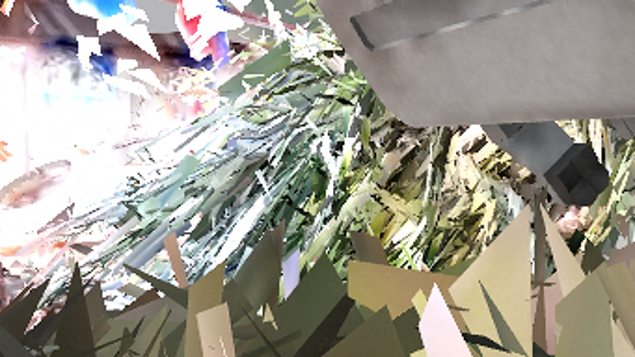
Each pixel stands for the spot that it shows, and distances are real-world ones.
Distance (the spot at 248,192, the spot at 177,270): 0.884 metres
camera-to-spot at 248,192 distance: 1.237 metres
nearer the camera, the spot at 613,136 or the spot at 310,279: the spot at 310,279
